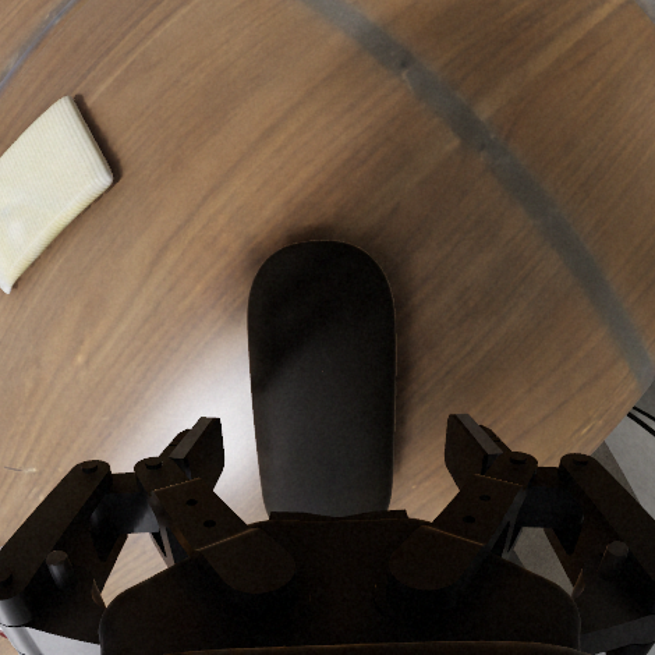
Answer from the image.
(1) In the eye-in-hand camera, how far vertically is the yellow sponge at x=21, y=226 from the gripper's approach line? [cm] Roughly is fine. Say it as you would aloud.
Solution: up by nine centimetres
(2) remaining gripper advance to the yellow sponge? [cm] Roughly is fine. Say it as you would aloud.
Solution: four centimetres
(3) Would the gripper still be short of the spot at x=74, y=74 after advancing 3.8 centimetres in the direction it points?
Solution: yes
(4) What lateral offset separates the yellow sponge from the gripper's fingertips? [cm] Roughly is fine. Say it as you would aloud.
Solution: left by eighteen centimetres
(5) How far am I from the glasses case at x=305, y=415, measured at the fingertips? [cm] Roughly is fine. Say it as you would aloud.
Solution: three centimetres
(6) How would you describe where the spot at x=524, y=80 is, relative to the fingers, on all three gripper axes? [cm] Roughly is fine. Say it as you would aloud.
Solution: right by eleven centimetres / up by eighteen centimetres / forward by six centimetres
